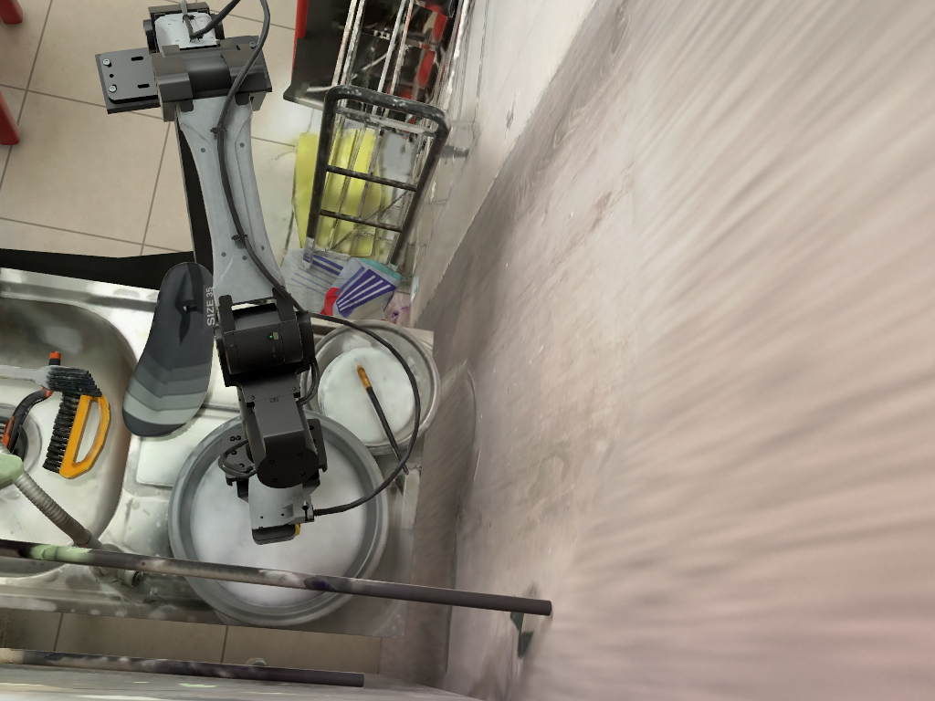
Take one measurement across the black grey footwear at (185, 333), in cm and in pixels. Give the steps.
True size ≈ 20.9 cm
Edges: (150, 437), (207, 270)
Size in the image = √((207 - 150)² + (437 - 270)²) = 176 px
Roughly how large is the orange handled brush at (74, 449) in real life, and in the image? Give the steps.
True size ≈ 10.6 cm
Edges: (67, 479), (89, 396)
Size in the image = √((89 - 67)² + (479 - 396)²) = 86 px
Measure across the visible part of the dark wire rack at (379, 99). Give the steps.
True size ≈ 18.4 cm
Edges: (320, 125), (445, 142)
Size in the image = √((445 - 320)² + (142 - 125)²) = 126 px
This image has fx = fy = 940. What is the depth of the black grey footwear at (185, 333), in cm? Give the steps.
Distance = focal length · true size / size in the image = 940 · 20.9 / 176 = 111.6 cm
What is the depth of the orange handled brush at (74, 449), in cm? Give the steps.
Distance = focal length · true size / size in the image = 940 · 10.6 / 86 = 115.9 cm
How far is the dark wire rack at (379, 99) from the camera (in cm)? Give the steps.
Distance = focal length · true size / size in the image = 940 · 18.4 / 126 = 137.3 cm
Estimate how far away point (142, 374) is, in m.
1.098
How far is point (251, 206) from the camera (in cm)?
83.3
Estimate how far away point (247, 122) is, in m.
0.830
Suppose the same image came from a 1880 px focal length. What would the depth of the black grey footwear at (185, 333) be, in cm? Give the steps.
Distance = focal length · true size / size in the image = 1880 · 20.9 / 176 = 223.2 cm
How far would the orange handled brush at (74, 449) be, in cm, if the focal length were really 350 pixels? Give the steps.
Distance = focal length · true size / size in the image = 350 · 10.6 / 86 = 43.1 cm
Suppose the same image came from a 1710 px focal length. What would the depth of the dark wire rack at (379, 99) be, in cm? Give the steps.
Distance = focal length · true size / size in the image = 1710 · 18.4 / 126 = 249.7 cm
